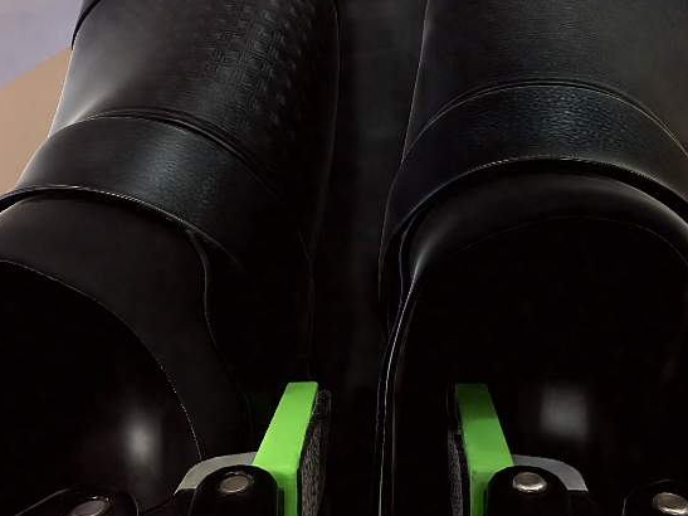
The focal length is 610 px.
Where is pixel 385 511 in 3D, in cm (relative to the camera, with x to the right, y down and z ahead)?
(0.7, 4.4, 10.4)

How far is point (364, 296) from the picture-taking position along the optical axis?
19.9 centimetres

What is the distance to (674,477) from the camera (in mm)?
137

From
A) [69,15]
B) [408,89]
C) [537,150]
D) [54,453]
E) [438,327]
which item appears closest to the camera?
[537,150]

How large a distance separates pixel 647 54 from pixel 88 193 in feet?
0.376

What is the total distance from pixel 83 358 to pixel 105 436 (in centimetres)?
2.4

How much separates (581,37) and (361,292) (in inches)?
4.17

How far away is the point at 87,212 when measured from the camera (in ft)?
0.365

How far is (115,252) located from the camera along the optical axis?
10.8 centimetres

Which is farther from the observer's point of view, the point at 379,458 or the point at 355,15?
the point at 355,15

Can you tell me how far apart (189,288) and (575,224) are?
0.109 meters

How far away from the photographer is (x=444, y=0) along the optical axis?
0.149 metres

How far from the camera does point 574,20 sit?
0.125 metres

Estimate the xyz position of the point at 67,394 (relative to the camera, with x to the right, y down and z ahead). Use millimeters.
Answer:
(-77, 38, 178)

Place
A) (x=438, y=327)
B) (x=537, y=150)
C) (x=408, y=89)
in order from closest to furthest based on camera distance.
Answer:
1. (x=537, y=150)
2. (x=438, y=327)
3. (x=408, y=89)

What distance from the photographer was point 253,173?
132mm

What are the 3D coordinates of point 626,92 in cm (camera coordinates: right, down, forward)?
(5.4, -3.1, 11.2)

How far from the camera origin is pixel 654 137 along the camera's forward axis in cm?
10.5

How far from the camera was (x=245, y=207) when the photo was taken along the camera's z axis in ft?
0.412

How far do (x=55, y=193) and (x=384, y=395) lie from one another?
71 millimetres

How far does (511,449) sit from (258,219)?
8.9cm

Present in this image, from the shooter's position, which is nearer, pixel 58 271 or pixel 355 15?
pixel 58 271

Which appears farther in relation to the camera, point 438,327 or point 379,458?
point 438,327
